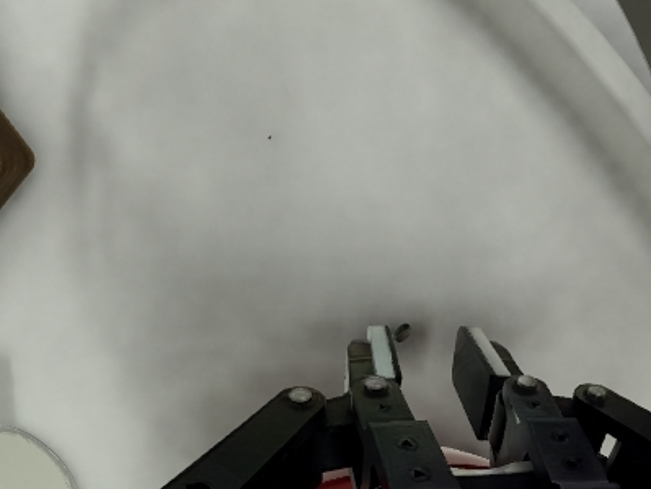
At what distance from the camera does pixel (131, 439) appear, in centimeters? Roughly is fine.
20
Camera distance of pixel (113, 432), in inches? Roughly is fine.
8
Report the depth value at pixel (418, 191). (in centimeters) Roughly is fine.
17
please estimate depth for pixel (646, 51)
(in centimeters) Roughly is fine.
83
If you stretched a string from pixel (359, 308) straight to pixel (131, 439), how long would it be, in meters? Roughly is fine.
0.12
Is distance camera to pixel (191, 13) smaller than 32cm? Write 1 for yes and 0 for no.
1
